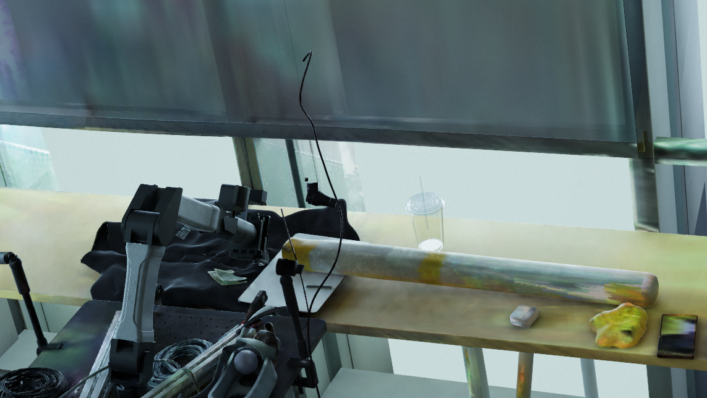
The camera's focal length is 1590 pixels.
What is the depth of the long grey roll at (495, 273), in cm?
350.7
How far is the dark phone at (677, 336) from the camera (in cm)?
326.8
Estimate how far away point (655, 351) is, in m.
3.202
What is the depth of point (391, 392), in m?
4.362
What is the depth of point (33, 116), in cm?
418.5
